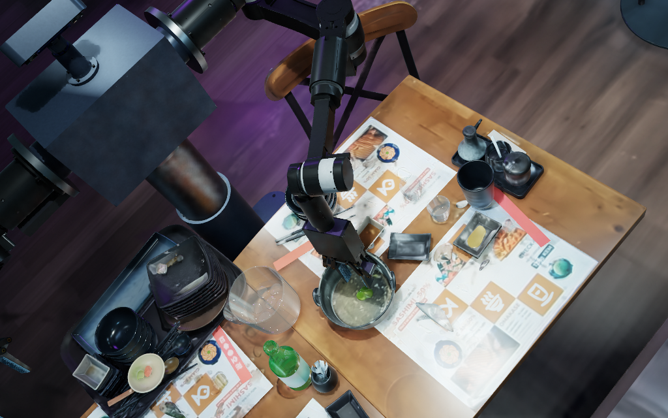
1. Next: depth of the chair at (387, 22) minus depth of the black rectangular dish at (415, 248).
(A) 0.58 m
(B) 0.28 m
B
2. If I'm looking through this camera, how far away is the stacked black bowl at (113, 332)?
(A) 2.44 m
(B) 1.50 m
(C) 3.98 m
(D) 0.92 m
B
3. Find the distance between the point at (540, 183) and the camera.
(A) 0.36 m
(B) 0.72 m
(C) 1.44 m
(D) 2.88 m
C
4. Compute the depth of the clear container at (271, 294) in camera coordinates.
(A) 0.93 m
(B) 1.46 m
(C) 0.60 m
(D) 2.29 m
B
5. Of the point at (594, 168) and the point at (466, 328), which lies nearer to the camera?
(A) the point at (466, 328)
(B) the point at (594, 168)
A
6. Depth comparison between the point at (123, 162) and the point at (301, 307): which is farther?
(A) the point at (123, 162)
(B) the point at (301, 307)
B
